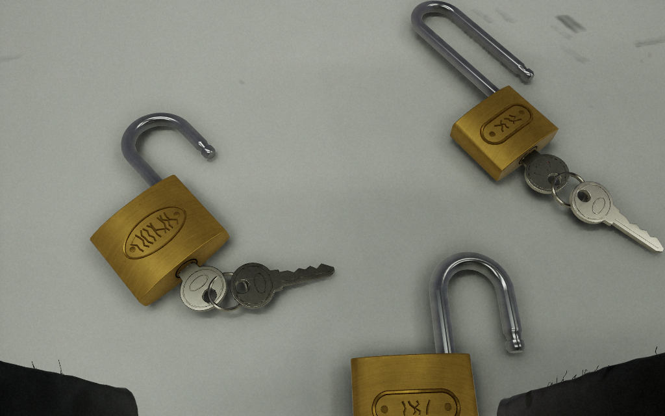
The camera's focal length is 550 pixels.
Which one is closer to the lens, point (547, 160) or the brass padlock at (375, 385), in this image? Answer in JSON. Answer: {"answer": "brass padlock at (375, 385)"}
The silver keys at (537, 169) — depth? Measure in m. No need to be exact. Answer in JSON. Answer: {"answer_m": 0.20}
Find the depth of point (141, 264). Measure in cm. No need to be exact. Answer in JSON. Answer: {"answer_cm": 18}
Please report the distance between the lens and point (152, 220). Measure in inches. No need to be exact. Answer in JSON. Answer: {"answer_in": 7}
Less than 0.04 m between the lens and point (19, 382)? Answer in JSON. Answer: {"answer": false}
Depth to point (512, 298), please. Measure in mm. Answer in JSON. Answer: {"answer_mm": 180}
